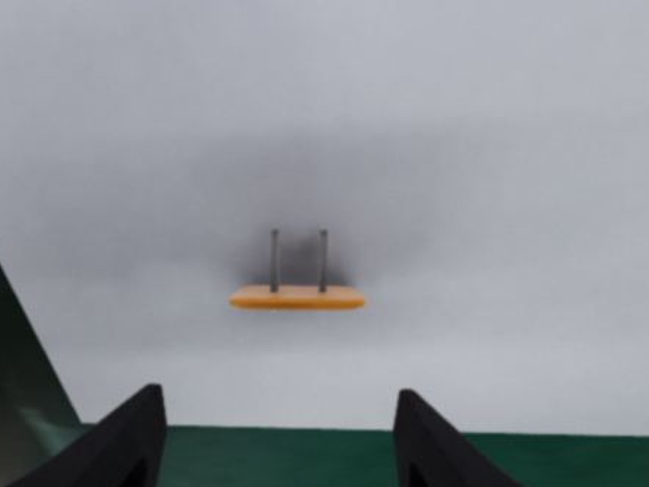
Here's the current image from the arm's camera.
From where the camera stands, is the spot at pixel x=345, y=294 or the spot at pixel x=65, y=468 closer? spot at pixel x=65, y=468
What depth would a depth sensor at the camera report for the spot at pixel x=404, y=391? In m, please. 0.101
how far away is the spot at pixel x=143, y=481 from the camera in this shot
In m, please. 0.089
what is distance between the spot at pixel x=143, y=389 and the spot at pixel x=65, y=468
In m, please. 0.030
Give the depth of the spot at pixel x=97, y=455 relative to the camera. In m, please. 0.069
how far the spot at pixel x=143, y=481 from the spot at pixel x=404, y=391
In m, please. 0.056
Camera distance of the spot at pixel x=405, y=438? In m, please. 0.097
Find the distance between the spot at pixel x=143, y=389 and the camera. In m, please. 0.095
